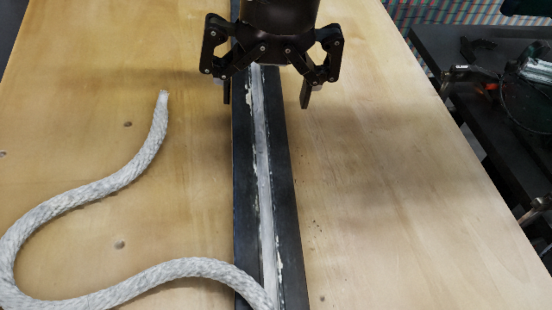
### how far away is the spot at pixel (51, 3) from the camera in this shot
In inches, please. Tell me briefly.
23.9 inches from the camera.

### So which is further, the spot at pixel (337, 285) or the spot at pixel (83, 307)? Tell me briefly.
Probably the spot at pixel (337, 285).

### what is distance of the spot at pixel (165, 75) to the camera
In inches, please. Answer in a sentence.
The depth is 21.4 inches.

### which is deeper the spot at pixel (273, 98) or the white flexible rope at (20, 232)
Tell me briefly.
Farther: the spot at pixel (273, 98)

